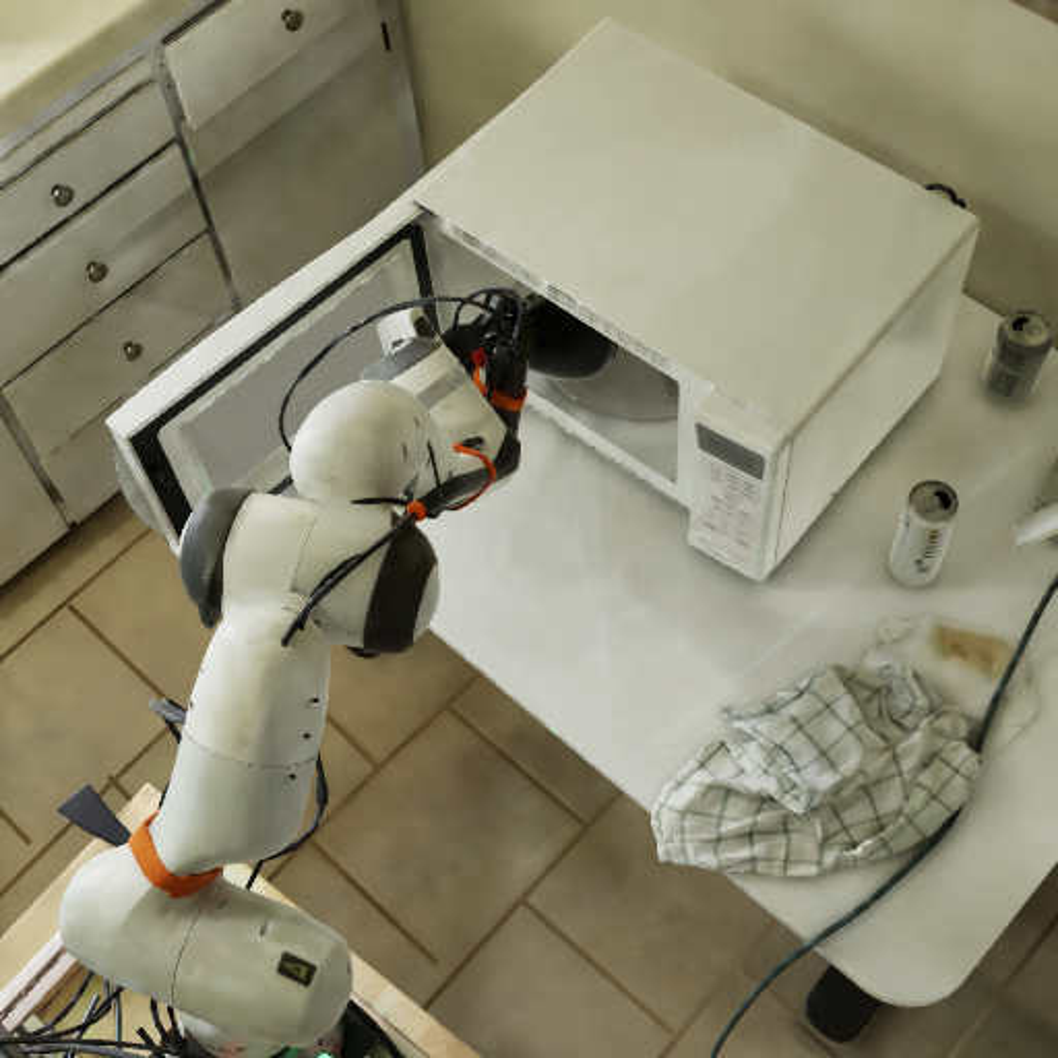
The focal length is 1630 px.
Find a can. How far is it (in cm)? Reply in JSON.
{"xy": [1011, 356], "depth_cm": 194.4}
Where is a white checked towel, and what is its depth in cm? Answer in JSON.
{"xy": [839, 775], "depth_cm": 175.3}
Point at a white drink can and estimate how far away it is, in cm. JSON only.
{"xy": [912, 554], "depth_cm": 185.1}
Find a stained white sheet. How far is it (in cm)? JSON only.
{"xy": [980, 658], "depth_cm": 186.4}
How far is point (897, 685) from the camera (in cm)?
183.0
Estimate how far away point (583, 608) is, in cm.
192.6
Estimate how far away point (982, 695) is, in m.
1.84
